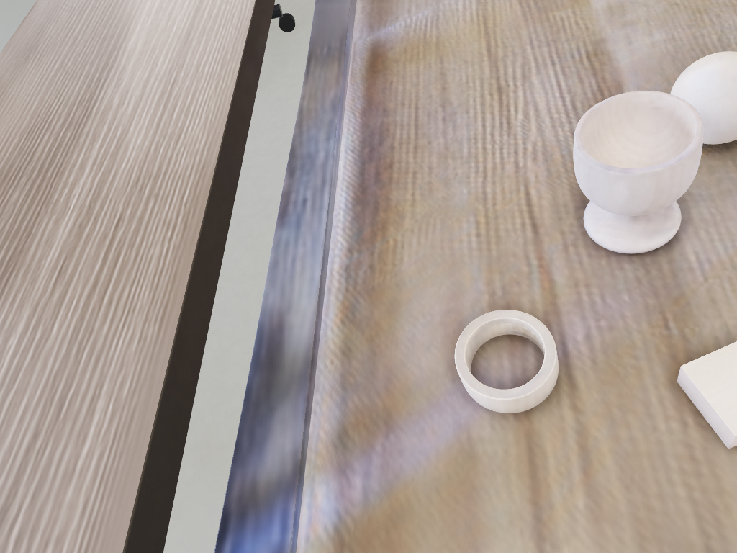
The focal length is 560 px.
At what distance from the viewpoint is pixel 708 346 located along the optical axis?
22.8cm

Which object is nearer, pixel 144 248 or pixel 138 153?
pixel 144 248

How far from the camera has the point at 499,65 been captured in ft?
1.21

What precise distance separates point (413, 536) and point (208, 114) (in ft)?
0.58

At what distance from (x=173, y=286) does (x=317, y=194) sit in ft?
0.66

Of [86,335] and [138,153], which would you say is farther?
[138,153]

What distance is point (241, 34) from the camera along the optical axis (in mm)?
217

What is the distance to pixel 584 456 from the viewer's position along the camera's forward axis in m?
0.22

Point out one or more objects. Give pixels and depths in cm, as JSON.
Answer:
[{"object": "light wooden egg cup", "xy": [638, 176], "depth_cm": 21.7}, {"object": "light wooden ring", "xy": [509, 401], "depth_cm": 22.8}]

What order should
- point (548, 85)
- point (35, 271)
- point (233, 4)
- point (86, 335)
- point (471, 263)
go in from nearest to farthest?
point (86, 335) → point (35, 271) → point (233, 4) → point (471, 263) → point (548, 85)

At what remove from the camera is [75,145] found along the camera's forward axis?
0.21m

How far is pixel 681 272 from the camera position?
9.82 inches

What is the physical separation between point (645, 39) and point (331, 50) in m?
0.21

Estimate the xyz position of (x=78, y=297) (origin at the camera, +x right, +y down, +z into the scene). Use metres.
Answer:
(-0.082, 0.006, 0.160)

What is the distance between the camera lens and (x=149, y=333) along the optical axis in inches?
5.63

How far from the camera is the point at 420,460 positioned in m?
0.24

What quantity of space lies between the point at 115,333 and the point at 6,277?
0.06m

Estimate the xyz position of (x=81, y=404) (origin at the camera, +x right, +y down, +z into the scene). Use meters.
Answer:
(-0.069, 0.031, 0.137)
